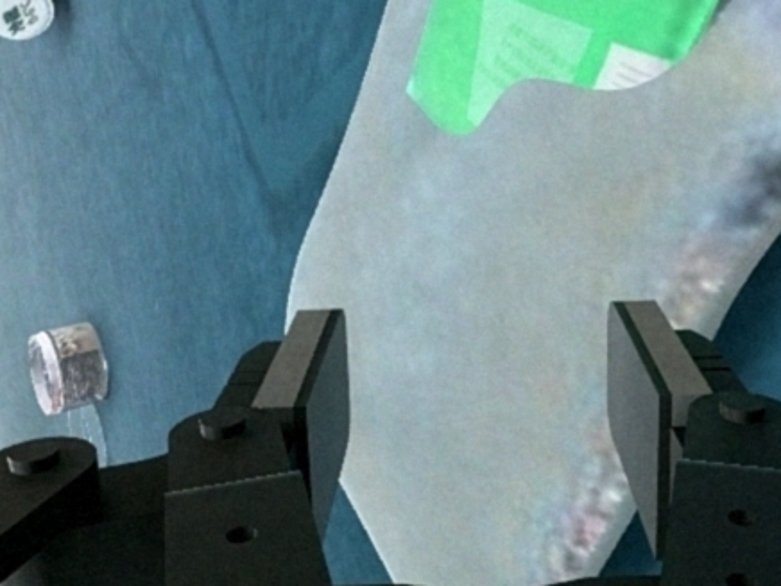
In a straight line, how far is the green flat sachet at 602,8 from the fingertips? (in centimetres) Roughly is fine.
Answer:
11 cm
What's the depth of pixel 226,90 in this frame? (in centimetres) Roughly is fine.
Answer:
48 cm
How should I move, left or right, to get my gripper in line with pixel 226,90?
Answer:
Left
